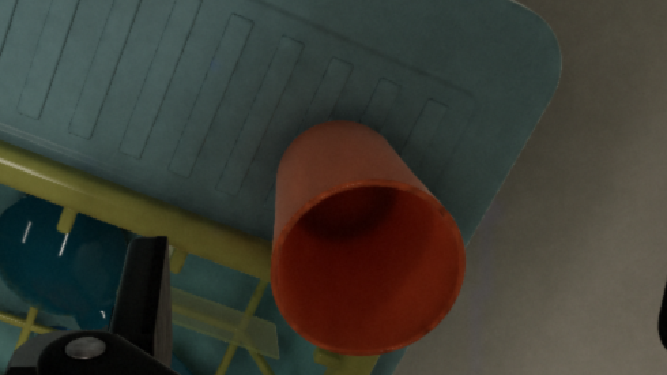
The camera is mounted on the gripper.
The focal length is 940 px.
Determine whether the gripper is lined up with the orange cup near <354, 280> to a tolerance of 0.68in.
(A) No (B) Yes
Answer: (A)
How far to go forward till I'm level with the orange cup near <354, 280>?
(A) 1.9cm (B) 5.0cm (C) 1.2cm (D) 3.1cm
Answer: (B)
